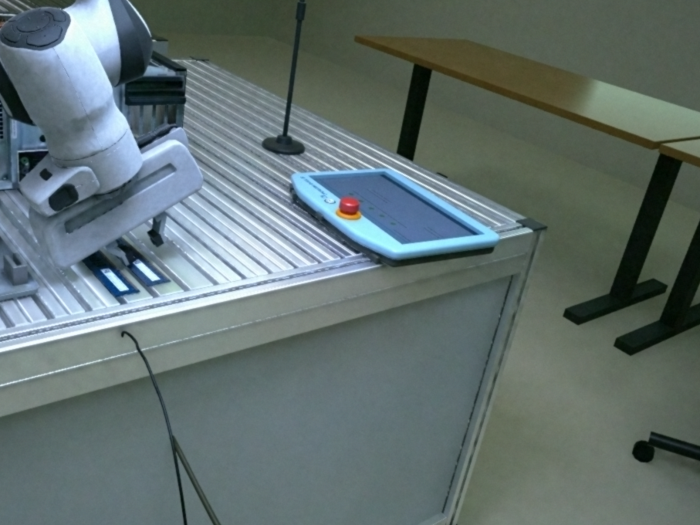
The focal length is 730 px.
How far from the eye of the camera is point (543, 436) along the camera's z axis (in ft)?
6.771

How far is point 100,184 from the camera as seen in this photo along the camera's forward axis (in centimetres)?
77.6

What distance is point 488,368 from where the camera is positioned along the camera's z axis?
135.9cm

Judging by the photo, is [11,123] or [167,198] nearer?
[167,198]

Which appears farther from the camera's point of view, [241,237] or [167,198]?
[241,237]

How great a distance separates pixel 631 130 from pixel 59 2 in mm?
1947

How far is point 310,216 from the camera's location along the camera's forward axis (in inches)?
44.55

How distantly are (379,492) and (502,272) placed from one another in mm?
457

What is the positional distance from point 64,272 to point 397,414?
62.3cm

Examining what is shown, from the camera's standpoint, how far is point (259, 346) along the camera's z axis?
95.4 centimetres

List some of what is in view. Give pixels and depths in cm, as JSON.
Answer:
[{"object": "teach pendant", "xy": [412, 235], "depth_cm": 105.5}, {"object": "ram stick", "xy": [117, 281], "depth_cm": 84.6}]

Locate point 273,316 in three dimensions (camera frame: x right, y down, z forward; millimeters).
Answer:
(-96, 69, 922)

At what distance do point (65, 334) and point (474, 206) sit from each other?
2.549 feet

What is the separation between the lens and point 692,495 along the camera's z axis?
1.941m

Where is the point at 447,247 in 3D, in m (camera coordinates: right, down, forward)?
(0.137, -0.021, 1.032)

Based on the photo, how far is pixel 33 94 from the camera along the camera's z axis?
2.316ft

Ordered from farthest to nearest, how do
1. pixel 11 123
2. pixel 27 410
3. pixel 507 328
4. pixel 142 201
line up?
pixel 507 328 > pixel 11 123 > pixel 142 201 > pixel 27 410

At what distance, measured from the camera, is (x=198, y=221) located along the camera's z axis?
1042mm
